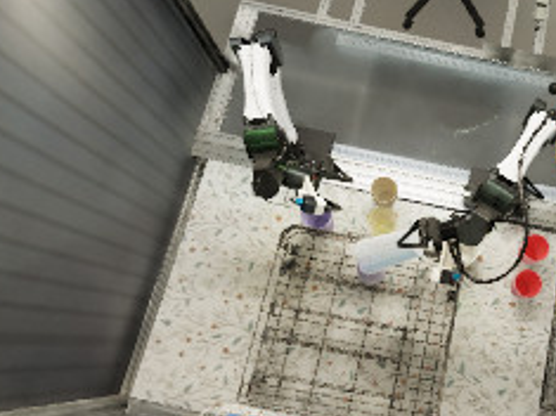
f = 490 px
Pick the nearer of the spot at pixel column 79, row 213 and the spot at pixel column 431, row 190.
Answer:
spot at pixel column 79, row 213
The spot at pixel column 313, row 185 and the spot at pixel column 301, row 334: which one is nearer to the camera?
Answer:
spot at pixel column 313, row 185
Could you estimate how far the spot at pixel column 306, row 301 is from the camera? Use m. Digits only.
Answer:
1.42
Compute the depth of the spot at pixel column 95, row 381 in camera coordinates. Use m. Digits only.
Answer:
1.42
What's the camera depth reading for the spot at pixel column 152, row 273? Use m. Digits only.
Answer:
1.56
